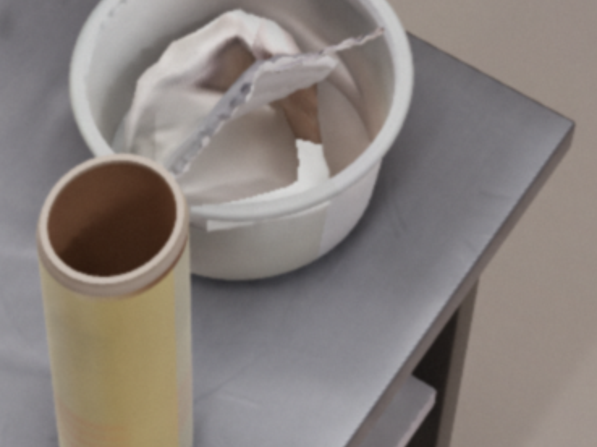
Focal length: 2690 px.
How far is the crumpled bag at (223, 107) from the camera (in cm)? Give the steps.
Real size ≈ 13.7 cm
Opposite edges: (137, 80), (321, 138)
Size in pixels = √((321 − 137)² + (138 − 80)²) = 193 px
Depth = focal length × real size / size in pixels = 2690 × 13.7 / 193 = 190.9 cm
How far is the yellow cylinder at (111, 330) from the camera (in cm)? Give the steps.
Real size ≈ 9.4 cm
Opposite edges: (47, 332), (190, 329)
Size in pixels = √((190 − 47)² + (332 − 329)²) = 143 px
Depth = focal length × real size / size in pixels = 2690 × 9.4 / 143 = 176.8 cm
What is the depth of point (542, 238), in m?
2.91
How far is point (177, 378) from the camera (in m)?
1.71
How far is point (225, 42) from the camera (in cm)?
193.3
